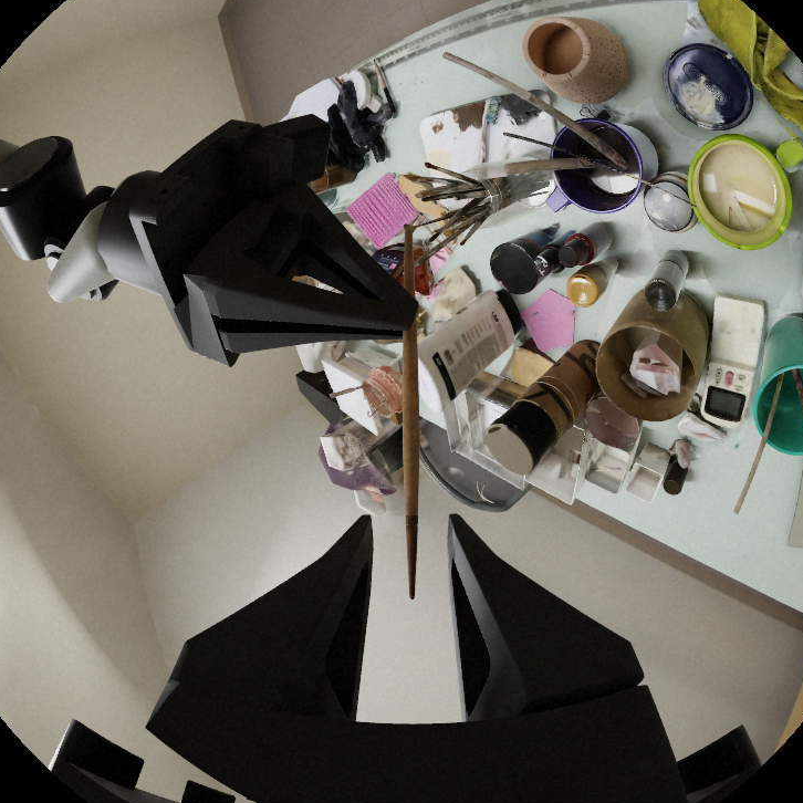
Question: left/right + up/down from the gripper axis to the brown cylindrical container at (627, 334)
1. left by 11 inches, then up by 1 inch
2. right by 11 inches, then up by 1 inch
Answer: 2

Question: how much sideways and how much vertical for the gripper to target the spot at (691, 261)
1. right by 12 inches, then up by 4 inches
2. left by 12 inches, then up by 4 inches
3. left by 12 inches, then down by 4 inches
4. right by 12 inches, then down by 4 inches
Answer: 1

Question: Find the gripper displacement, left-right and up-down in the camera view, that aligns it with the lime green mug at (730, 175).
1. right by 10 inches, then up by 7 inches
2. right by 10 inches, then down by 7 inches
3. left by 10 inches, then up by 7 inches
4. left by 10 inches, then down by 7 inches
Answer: 1

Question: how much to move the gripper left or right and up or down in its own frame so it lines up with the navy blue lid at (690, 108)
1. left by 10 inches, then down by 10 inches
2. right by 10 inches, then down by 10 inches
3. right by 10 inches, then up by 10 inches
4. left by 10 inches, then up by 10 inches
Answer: 3

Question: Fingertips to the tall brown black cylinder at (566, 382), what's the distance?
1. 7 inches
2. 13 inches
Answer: 2

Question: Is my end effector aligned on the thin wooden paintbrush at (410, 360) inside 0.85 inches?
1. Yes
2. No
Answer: 2

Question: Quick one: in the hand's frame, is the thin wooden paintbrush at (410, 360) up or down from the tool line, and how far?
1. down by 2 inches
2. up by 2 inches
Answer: 2

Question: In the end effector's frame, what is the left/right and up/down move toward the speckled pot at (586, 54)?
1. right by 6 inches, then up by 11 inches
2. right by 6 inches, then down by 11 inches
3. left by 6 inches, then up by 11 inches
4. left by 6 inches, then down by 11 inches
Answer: 1

